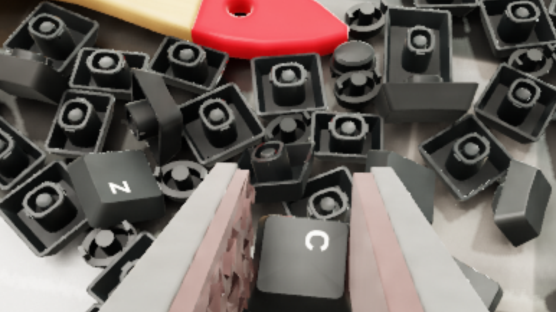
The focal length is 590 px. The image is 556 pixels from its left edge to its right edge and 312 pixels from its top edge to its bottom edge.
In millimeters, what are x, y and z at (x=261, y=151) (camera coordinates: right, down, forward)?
(-4, -1, 135)

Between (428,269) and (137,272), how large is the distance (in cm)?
2.8

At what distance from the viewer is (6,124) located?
14.6 cm

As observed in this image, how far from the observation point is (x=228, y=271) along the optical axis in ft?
0.215

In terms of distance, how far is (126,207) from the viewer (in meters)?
0.131

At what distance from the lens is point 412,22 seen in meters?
0.163

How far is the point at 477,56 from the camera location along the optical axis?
0.161 m

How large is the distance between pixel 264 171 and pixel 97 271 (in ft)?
0.145

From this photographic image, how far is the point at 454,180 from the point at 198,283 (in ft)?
0.327

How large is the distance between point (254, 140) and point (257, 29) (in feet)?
0.100

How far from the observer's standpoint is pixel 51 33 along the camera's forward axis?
15.6 centimetres

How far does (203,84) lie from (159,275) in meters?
0.106

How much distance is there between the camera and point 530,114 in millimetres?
149

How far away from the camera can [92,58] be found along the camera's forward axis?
0.151 meters

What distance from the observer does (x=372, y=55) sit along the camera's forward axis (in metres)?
0.152

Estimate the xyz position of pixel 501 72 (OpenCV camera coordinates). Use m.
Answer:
(0.059, -0.022, 0.152)

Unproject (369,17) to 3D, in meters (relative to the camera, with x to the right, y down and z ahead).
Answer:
(0.025, -0.037, 0.159)
